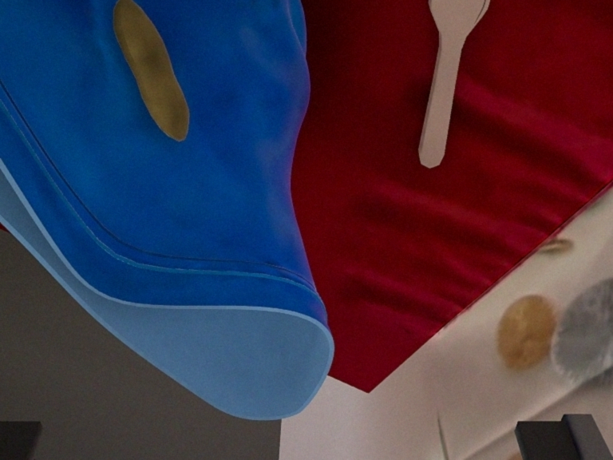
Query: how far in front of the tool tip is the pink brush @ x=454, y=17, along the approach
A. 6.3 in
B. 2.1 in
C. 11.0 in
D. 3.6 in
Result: C
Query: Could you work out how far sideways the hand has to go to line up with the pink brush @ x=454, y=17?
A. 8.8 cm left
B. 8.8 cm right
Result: B
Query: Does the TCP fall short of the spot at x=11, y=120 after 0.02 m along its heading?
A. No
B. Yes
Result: B
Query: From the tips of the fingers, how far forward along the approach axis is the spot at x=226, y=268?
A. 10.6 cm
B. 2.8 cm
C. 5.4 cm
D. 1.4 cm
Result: C
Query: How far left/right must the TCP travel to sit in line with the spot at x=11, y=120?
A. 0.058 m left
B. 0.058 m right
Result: A
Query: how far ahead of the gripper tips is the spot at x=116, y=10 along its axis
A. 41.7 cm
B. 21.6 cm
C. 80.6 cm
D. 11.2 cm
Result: D
